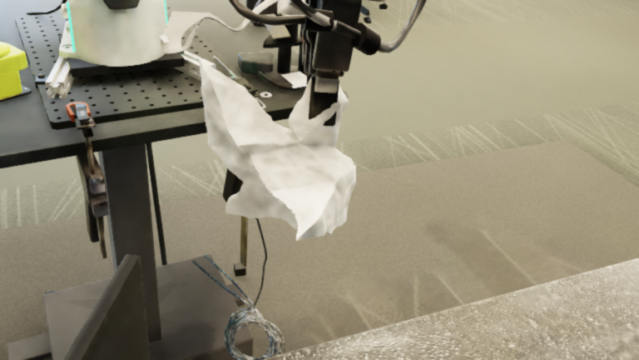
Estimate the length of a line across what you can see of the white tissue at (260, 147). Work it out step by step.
True span ≈ 9.9 cm
Opposite edges: (216, 153), (336, 139)
Span in the image = sqrt((336 - 216)^2 + (153 - 139)^2) = 121 px
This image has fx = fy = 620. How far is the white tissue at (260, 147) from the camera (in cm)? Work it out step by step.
Distance from the camera = focal length * true span / span in the image = 620 * 9.9 / 121 = 50.7 cm
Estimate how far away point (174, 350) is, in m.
1.436
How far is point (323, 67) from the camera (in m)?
0.454
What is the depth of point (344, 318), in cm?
172.4
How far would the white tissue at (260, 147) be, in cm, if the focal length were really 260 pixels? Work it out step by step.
Distance from the camera = focal length * true span / span in the image = 260 * 9.9 / 121 = 21.3 cm
